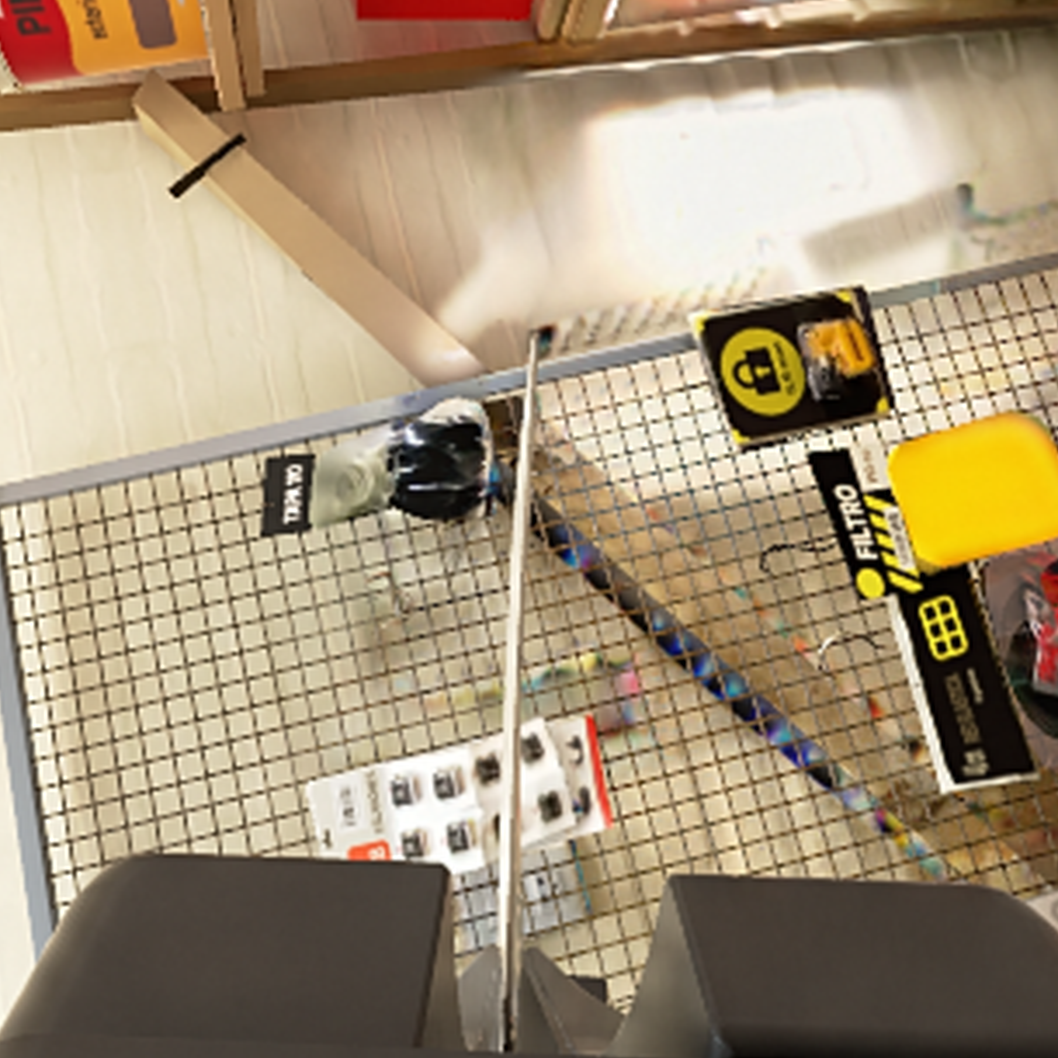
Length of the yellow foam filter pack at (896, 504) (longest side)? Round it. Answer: 23 centimetres
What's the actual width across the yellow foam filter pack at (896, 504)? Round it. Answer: 12 centimetres
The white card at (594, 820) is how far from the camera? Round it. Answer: 77 centimetres
